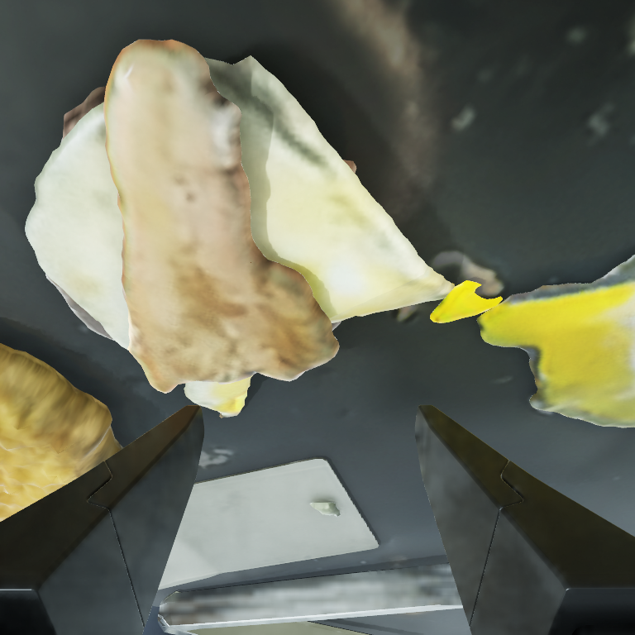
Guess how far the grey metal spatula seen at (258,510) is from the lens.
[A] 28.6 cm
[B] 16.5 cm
A
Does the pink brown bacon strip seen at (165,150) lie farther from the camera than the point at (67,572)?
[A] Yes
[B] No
A
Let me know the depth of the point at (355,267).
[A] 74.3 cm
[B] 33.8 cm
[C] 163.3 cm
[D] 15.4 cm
D
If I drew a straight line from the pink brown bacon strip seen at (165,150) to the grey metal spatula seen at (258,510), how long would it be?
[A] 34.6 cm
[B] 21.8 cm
B
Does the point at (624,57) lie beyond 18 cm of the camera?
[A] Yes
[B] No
B
